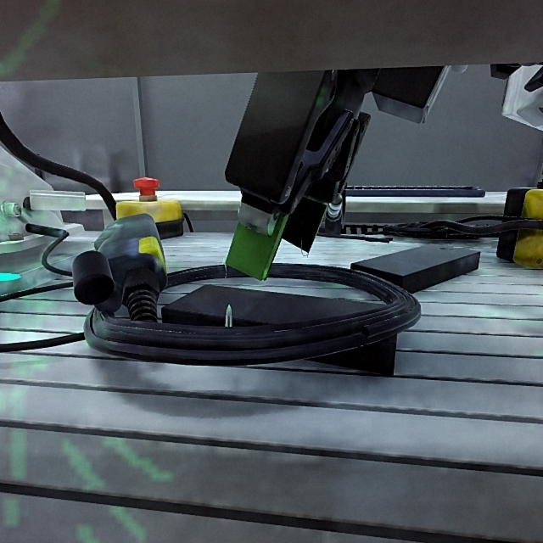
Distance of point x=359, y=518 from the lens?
11.3cm

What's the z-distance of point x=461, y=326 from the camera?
25.2cm

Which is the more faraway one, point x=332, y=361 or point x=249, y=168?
Point x=332, y=361

